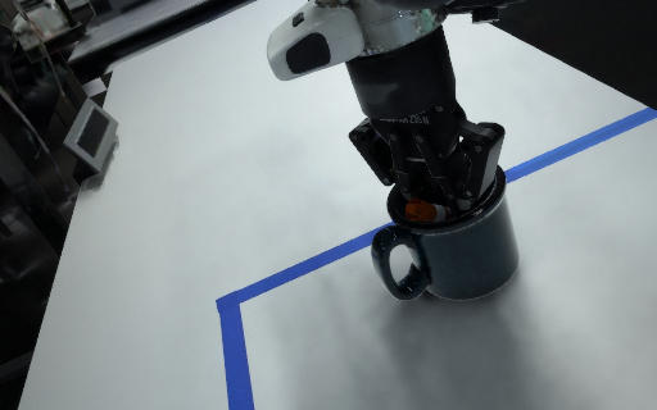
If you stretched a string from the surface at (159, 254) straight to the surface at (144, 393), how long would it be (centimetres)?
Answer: 24
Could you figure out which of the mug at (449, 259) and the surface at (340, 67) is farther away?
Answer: surface at (340, 67)
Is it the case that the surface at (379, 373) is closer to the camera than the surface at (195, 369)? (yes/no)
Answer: Yes
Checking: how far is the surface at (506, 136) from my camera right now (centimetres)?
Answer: 72
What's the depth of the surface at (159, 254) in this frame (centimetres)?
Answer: 80
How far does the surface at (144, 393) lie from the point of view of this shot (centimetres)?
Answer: 60
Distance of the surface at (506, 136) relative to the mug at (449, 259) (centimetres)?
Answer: 27
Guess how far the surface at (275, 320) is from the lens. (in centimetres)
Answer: 61
